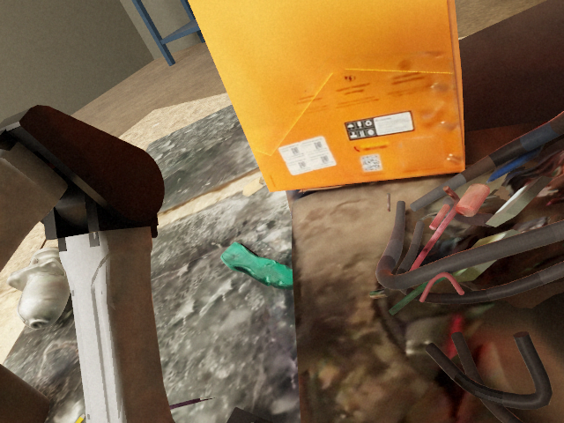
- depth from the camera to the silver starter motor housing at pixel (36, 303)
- Roughly 786 mm
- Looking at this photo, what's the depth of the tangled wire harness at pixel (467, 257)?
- Roughly 268 mm
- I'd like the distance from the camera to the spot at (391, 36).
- Roughly 396 mm
